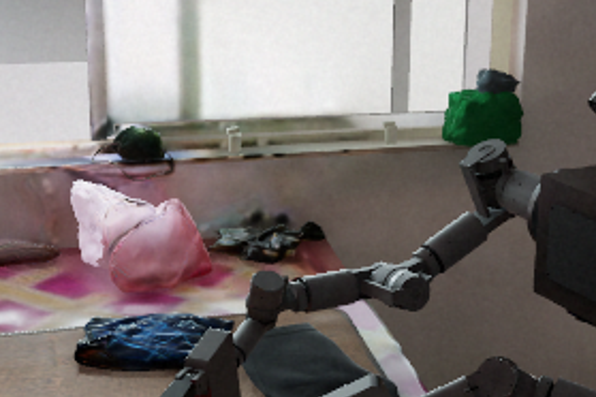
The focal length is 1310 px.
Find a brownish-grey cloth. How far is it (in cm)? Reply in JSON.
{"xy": [11, 257], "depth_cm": 336.4}
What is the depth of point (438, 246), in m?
2.68
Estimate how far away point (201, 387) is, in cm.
233.3
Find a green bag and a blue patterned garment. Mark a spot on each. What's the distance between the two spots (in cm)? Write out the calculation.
Green bag: at (464, 124), depth ≈ 369.5 cm
Blue patterned garment: at (146, 331), depth ≈ 288.7 cm
Offset in the image plane ≈ 90.8 cm
Depth offset = 369.5 − 288.7 = 80.8 cm
Straight-line distance = √(offset in the image plane² + depth offset²) = √(90.8² + 80.8²) = 121.5 cm
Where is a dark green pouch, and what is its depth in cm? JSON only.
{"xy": [139, 139], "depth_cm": 345.5}
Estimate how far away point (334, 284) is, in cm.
262.4
